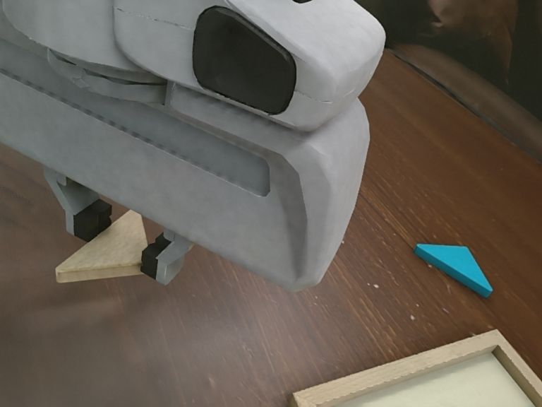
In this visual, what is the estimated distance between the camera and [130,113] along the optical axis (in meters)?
0.180

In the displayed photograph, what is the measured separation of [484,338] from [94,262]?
24.7cm

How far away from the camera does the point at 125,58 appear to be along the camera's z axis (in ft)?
0.461

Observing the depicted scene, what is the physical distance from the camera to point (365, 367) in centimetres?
28.8

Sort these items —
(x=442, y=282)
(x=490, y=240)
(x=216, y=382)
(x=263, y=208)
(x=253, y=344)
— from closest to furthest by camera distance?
(x=263, y=208), (x=216, y=382), (x=253, y=344), (x=442, y=282), (x=490, y=240)

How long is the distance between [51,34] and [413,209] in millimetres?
350

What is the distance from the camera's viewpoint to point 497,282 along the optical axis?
375mm

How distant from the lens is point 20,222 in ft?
1.044

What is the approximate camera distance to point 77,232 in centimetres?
24.4

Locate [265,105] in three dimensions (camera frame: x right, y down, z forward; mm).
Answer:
(-2, -28, 134)

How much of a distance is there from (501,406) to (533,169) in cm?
33.8

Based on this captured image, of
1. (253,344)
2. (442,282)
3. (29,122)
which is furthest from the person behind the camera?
(442,282)

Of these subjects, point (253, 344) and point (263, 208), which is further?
point (253, 344)

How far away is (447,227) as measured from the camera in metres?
0.416

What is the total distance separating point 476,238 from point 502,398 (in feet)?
0.517

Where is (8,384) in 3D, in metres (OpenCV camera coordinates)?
(-0.131, 0.090, 0.236)

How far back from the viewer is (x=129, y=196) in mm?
198

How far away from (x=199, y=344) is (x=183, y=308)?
0.027 meters

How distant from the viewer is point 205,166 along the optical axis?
0.177 meters

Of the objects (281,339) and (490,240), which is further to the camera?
(490,240)

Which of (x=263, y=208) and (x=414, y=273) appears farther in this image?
(x=414, y=273)

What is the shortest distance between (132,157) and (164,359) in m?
0.130

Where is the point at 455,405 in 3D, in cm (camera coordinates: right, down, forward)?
(10.8, 11.8, 27.8)
